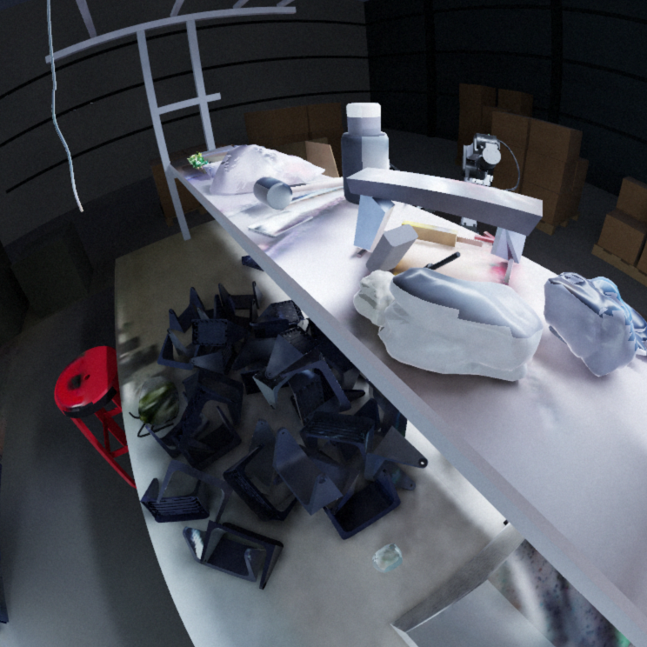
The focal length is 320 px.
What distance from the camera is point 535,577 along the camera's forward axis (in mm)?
224

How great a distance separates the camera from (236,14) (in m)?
1.068

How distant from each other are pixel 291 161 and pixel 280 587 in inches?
38.37

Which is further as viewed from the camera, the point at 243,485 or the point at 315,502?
the point at 243,485

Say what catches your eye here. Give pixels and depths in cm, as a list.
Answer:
- bracket moulding (230, 441): 70.9 cm
- grey beam (470, 203): 32.2 cm

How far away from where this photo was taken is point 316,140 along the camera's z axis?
1713mm

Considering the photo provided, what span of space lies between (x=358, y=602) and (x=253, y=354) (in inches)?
26.24

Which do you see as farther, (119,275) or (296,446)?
(119,275)

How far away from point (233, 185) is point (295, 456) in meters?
0.644

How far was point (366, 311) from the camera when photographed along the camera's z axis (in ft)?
1.076

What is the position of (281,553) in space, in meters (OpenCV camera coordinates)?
(-0.083, 0.448, 0.519)

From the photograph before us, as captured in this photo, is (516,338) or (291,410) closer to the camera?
(516,338)

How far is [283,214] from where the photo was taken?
58.8 cm

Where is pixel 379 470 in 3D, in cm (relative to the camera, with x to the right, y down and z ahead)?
(11.7, 30.8, 62.8)

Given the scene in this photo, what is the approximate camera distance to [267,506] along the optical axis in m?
0.548

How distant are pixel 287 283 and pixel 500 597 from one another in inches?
18.72

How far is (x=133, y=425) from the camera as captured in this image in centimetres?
76.6

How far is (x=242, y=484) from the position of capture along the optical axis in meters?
0.573
